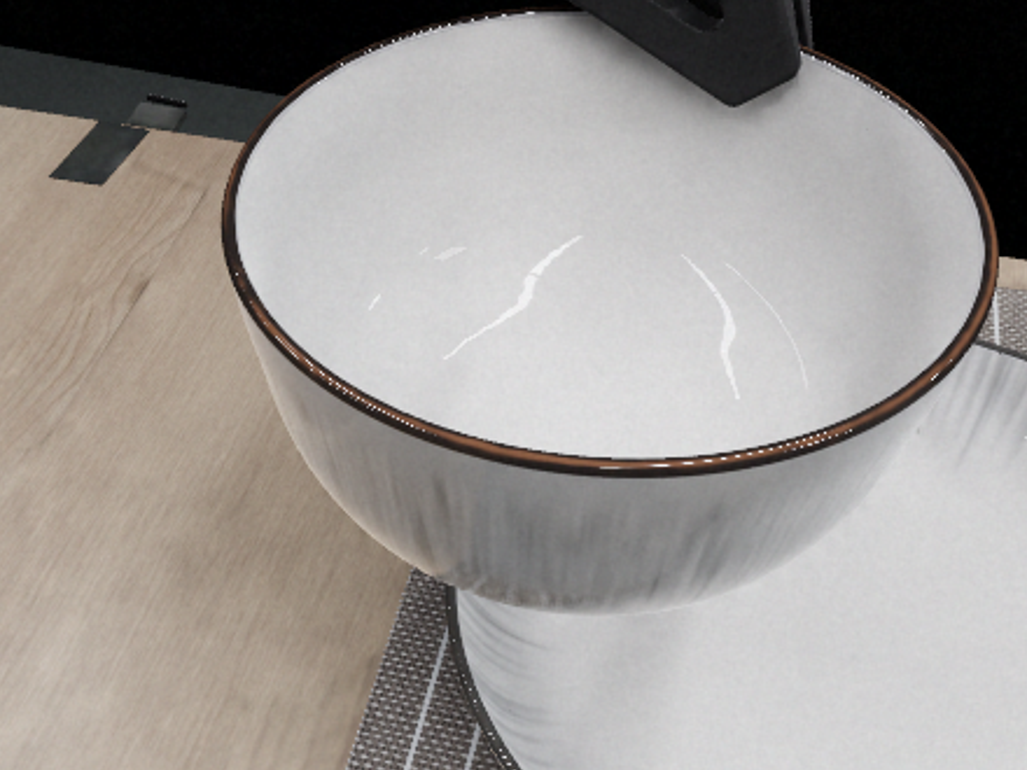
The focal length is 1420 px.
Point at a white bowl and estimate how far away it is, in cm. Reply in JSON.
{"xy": [755, 302], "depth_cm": 26.4}
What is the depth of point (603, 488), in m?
0.181
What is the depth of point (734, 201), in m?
0.265
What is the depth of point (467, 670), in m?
0.288
